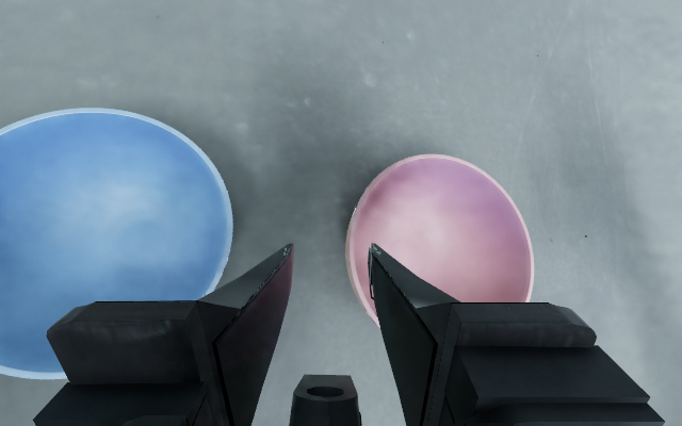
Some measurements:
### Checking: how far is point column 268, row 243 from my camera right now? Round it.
about 25 centimetres

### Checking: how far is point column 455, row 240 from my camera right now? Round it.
about 27 centimetres

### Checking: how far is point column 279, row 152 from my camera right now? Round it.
about 27 centimetres

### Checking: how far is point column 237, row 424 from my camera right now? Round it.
about 8 centimetres

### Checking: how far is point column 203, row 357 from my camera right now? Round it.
about 6 centimetres

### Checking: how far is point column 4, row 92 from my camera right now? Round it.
about 23 centimetres

